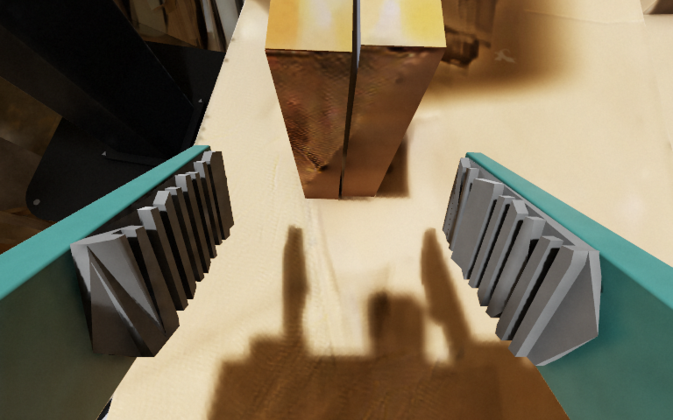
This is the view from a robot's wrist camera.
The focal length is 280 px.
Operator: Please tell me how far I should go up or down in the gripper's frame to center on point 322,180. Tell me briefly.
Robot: It's 0.7 inches down.
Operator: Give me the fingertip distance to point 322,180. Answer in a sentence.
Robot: From the fingertips, the distance to point 322,180 comes to 2.2 inches.
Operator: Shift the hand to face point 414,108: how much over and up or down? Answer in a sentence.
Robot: Depth aside, aligning with point 414,108 needs a move of 0.9 inches to the right and 0.8 inches up.
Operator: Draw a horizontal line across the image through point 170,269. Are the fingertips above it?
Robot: Yes.
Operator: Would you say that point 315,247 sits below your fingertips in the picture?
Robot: Yes.
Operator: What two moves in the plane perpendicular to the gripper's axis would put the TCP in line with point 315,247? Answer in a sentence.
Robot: The gripper should go 0.5 inches to the left and 2.3 inches down.
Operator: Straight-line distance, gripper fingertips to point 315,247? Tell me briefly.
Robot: The separation between the fingertips and point 315,247 measures 3.1 inches.
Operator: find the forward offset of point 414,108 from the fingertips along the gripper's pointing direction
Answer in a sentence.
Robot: The forward distance from the fingertips along the approach axis to point 414,108 is 0.6 inches.
